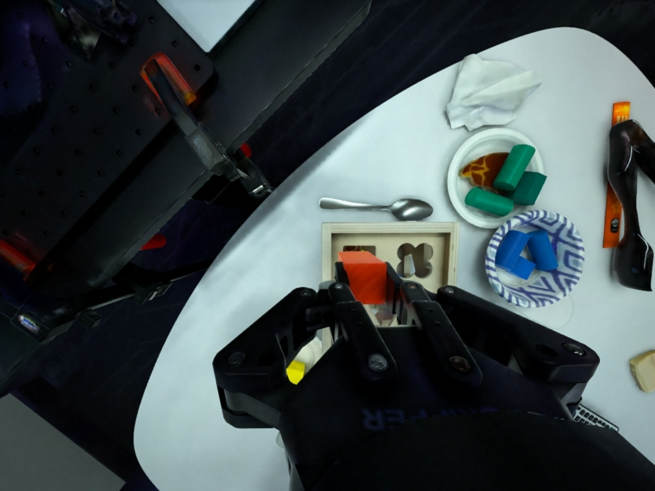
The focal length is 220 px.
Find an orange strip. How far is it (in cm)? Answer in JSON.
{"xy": [609, 241], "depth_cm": 37.0}
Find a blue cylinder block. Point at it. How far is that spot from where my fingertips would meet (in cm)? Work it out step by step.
Where the fingertips would meet: at (361, 273), depth ≈ 17.0 cm
Blue cylinder block: at (512, 250), depth ≈ 34.1 cm
Forward = object depth − fingertip depth = 34.1 − 17.0 = 17.1 cm
Right of the fingertips ≈ 26.0 cm
Down from the fingertips ≈ -1.3 cm
Total distance = √(forward² + right² + down²) = √(17.1² + 26.0² + (-1.3)²) = 31.1 cm
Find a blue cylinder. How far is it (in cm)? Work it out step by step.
Position in the image: (538, 254)
Opposite edges: (533, 230), (547, 270)
Apparent size = √((547 − 533)² + (270 − 230)²) = 42 px
Physical size ≈ 6.5 cm
Distance = focal length × physical size ÷ apparent size = 220 × 6.5 ÷ 42 = 34.0 cm
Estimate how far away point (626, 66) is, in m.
0.345
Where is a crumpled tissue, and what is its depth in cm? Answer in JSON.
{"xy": [506, 85], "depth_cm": 30.3}
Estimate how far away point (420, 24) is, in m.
1.017
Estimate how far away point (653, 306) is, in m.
0.390
